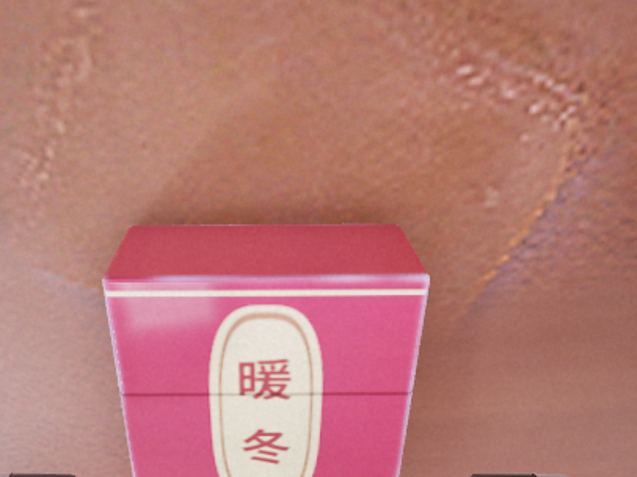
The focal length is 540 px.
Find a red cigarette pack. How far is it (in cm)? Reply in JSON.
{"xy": [298, 360], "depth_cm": 9.8}
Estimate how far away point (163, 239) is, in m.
0.104
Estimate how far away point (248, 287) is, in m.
0.091
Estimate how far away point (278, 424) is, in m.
0.105
